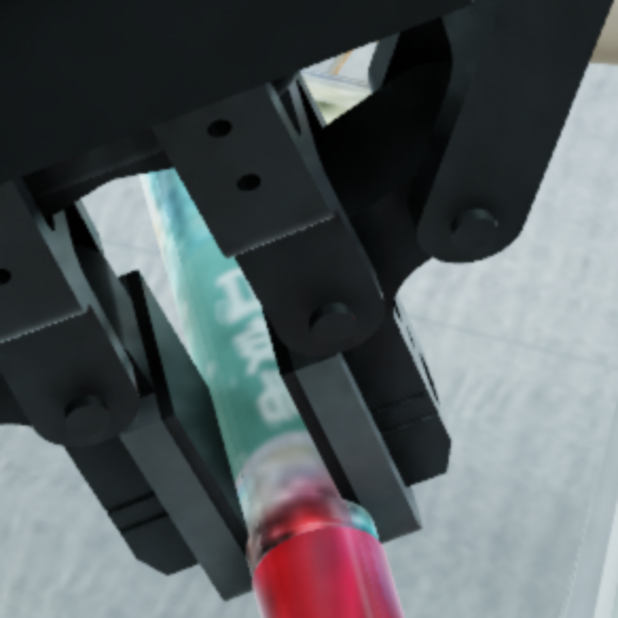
<question>Work out how far the spot at pixel [265, 487] is from the camera's viewpoint.</question>
<answer>50.1 centimeters</answer>
<question>Depth to the spot at pixel [346, 587], please.</question>
<answer>49.0 centimeters</answer>
<question>What depth does the camera see the spot at pixel [151, 382] at?</question>
<answer>48.5 centimeters</answer>
<question>Compute the norm of the vector from the spot at pixel [151, 382] to the spot at pixel [265, 487].</question>
<answer>2.3 centimeters</answer>
<question>How far is the spot at pixel [492, 206] from where the picture was taken?</question>
<answer>46.7 centimeters</answer>
<question>Estimate how far from the lens the spot at pixel [257, 430] is.</question>
<answer>50.6 centimeters</answer>
<question>Say the depth of the spot at pixel [409, 348].</question>
<answer>49.0 centimeters</answer>
<question>Where along the depth axis is the spot at pixel [392, 339], counting from the camera?</question>
<answer>48.7 centimeters</answer>
